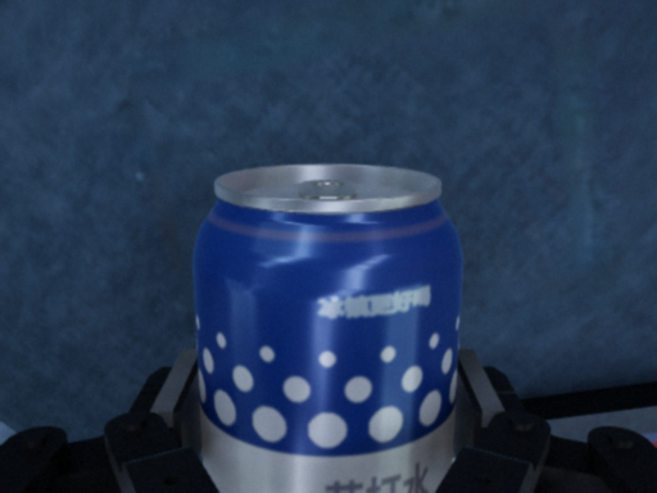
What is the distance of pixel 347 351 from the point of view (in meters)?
0.134

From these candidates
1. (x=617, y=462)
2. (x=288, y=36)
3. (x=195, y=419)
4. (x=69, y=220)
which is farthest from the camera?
(x=69, y=220)

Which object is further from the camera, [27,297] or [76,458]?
[27,297]

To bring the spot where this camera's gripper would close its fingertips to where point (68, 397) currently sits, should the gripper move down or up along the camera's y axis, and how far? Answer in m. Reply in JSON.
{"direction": "down", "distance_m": 0.024}

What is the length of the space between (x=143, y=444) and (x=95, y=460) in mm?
12

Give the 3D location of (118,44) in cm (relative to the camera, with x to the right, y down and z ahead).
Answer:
(-7.3, -7.1, 23.3)

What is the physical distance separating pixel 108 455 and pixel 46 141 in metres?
0.148

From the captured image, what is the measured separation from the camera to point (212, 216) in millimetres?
151

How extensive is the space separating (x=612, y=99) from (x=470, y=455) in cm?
15.9

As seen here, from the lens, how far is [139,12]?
0.230 meters

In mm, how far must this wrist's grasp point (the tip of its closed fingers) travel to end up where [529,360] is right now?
107

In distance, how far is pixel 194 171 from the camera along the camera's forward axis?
244 millimetres

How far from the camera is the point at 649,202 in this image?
238mm

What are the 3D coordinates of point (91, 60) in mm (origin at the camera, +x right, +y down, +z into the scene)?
(-84, -65, 235)

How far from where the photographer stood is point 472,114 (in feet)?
0.765

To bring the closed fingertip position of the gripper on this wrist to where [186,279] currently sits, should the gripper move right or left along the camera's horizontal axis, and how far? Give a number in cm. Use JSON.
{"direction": "left", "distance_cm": 5.4}

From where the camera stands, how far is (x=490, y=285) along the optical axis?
0.250 m

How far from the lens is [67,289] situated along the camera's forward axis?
0.260 m

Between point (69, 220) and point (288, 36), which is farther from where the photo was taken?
point (69, 220)

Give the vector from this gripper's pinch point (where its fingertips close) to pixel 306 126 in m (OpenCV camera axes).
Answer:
(-0.008, -0.080, 0.054)

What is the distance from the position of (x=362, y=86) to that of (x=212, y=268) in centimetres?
11.5

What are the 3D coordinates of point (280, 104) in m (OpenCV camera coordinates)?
(-0.017, -0.050, 0.236)

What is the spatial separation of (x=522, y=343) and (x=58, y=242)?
0.597 ft

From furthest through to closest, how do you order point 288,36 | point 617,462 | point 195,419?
1. point 288,36
2. point 195,419
3. point 617,462

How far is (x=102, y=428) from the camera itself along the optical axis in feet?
0.905

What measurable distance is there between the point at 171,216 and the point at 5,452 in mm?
131

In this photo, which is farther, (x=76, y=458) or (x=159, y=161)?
(x=159, y=161)
